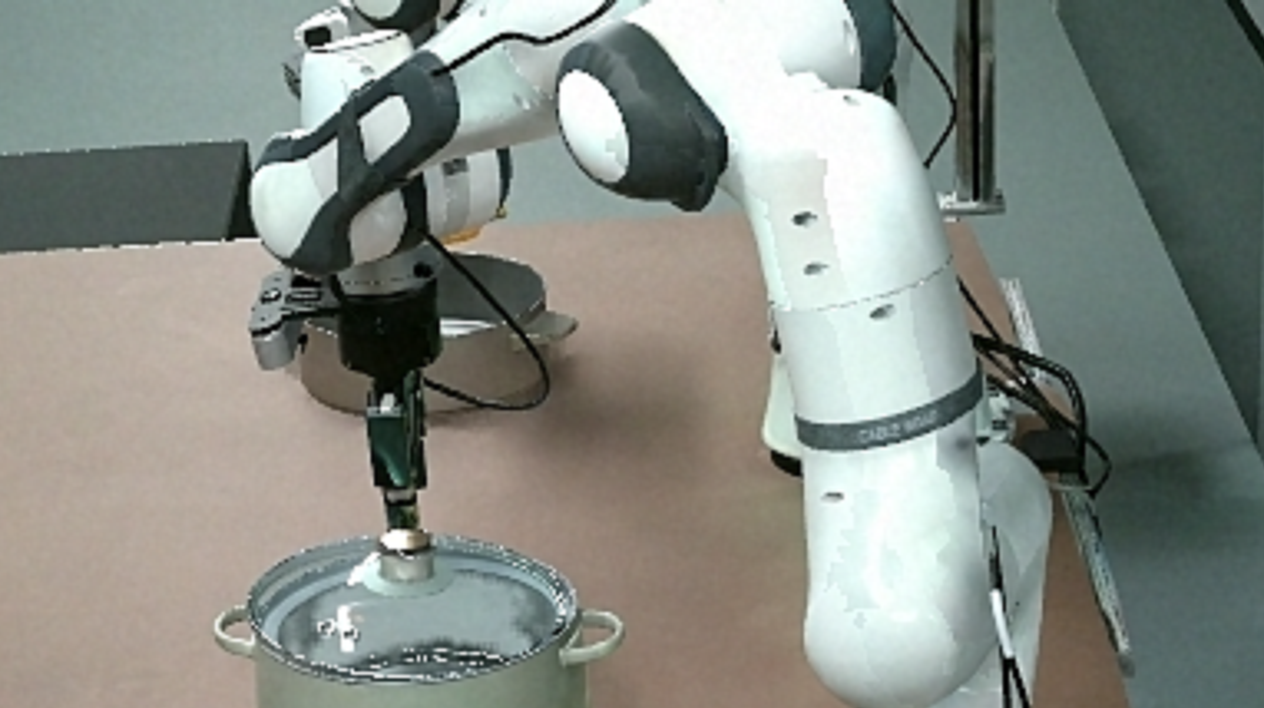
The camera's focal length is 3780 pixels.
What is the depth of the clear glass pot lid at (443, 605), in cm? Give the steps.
True span ≈ 23.6 cm
Opposite edges: (248, 605), (565, 605)
Apparent span = 565 − 248 = 317 px
Distance from the camera = focal length × true span / apparent span = 3780 × 23.6 / 317 = 281.4 cm
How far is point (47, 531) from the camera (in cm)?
335.7
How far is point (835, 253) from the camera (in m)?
2.17
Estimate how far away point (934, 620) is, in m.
2.18
